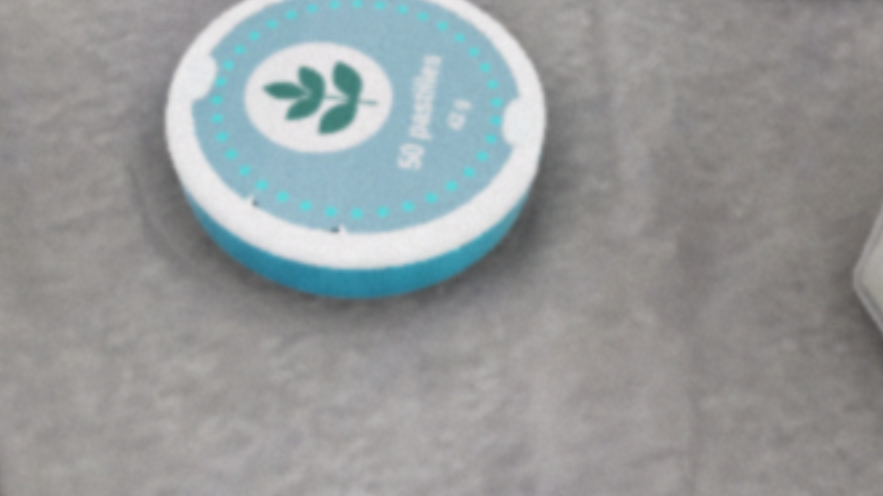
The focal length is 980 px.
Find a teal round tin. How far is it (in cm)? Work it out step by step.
Position in the image: (337, 161)
Endpoints: (168, 136), (544, 136)
Size in pixels = 544 - 168 = 376 px
Actual size ≈ 7.5 cm
Depth = focal length × actual size / size in pixels = 980 × 7.5 / 376 = 19.5 cm
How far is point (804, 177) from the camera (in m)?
0.216
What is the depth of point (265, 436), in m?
0.185
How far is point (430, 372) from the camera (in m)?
0.192
